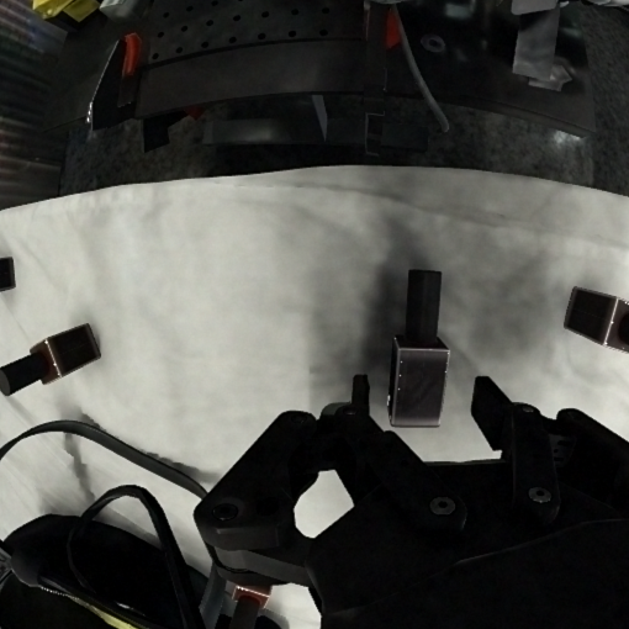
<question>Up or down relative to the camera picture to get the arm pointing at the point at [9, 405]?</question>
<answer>Down.</answer>
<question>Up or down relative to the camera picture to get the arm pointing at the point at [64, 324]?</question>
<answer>Up.</answer>
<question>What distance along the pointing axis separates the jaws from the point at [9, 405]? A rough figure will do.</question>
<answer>2 cm.</answer>
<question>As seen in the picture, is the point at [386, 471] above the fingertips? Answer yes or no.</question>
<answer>No.</answer>
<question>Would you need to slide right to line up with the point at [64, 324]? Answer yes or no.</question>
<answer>No.</answer>
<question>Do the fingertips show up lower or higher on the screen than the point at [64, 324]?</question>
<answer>Lower.</answer>
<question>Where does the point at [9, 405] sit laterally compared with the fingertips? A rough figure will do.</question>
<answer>Left by 38 cm.</answer>
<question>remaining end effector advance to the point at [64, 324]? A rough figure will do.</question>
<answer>2 cm.</answer>
